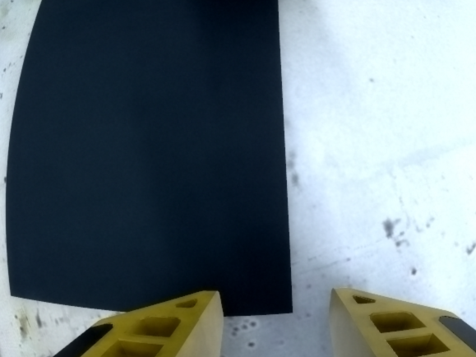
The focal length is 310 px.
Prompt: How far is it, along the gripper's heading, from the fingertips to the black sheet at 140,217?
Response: Roughly 1.8 inches ahead of the tips.

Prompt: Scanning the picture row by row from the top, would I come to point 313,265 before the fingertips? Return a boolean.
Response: True.

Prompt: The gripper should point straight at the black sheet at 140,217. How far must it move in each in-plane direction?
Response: Shift 2.4 inches to the left and 0.2 inches up.

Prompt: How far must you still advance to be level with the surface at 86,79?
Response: Around 3.2 inches to go.

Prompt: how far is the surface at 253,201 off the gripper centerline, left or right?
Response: 0.4 inches to the left to line up with the surface at 253,201.

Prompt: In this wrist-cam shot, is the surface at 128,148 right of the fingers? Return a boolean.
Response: false

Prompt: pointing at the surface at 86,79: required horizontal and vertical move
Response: 3.9 inches to the left and 2.6 inches up should do it.

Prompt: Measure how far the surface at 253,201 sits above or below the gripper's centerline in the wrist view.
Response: Approximately 0.5 inches up.

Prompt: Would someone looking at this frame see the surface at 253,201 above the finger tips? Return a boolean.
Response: True.

